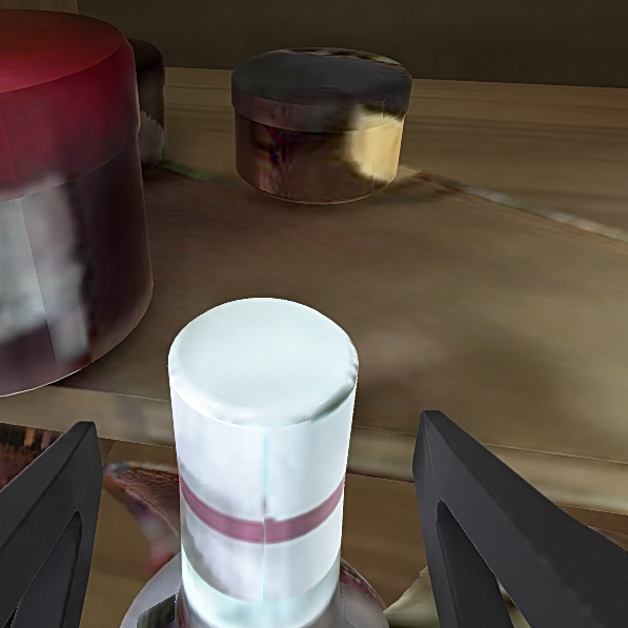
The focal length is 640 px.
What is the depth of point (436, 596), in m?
0.101
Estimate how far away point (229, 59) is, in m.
0.338
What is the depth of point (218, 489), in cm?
10.0
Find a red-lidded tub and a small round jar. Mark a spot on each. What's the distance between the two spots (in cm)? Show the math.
Red-lidded tub: at (34, 160), depth ~ 11.1 cm
Small round jar: at (324, 116), depth ~ 19.1 cm
Gap in the image plane ~ 6.7 cm
Depth gap = 19.1 - 11.1 = 8.0 cm
Total distance = sqrt(gap in the image plane**2 + depth gap**2) = sqrt(6.7**2 + 8.0**2) = 10.4 cm
